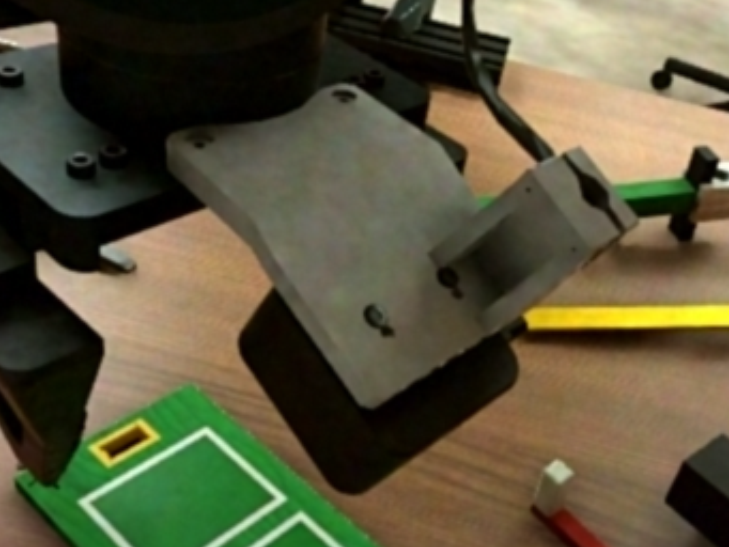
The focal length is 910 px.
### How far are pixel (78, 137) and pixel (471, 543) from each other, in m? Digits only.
0.202

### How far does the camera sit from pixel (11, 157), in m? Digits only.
0.178

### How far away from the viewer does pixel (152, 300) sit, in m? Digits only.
0.397

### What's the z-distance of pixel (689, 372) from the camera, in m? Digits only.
0.409

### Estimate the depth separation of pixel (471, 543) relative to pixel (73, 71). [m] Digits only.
0.124

